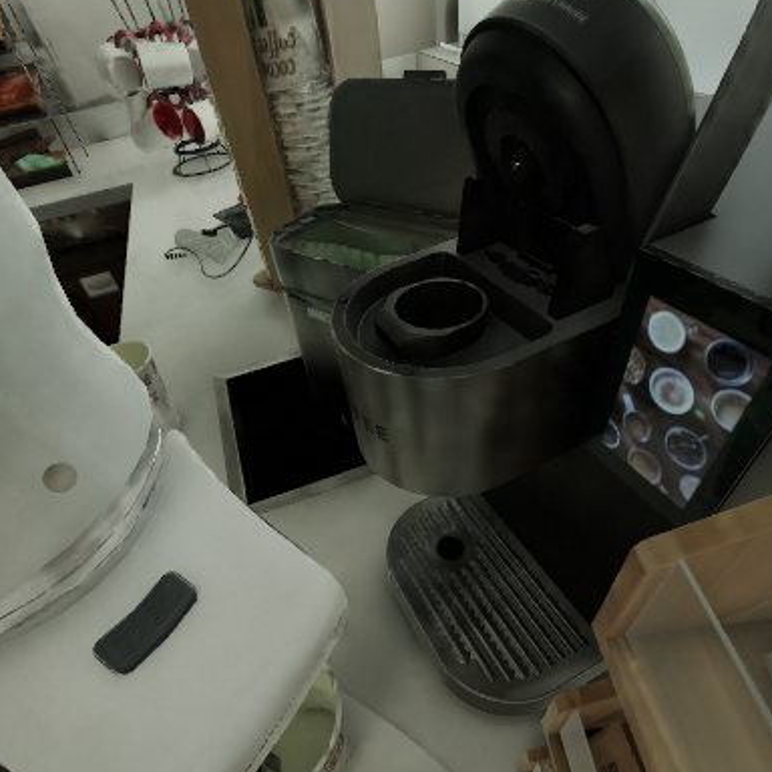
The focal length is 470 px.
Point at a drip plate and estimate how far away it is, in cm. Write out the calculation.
Location: (443, 582)
Edges: (404, 511), (554, 693)
Span in the image = √((554 - 404)² + (693 - 511)²) = 236 px
Physical span ≈ 19.8 cm
Depth = focal length · physical span / span in the image = 470 · 19.8 / 236 = 39.4 cm
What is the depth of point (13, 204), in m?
0.081
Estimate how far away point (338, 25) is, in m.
0.542
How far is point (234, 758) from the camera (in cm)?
9.1
